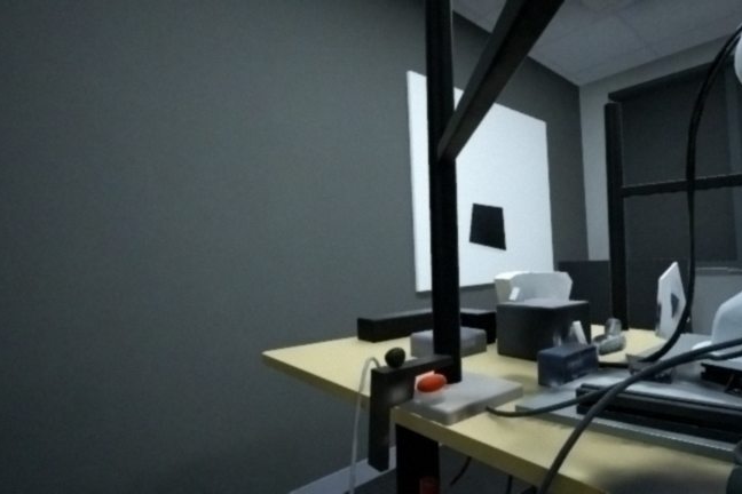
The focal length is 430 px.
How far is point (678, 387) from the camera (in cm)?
48.9
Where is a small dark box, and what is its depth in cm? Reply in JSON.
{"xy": [583, 355], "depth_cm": 54.8}
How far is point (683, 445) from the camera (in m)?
0.35
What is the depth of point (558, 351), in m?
0.54
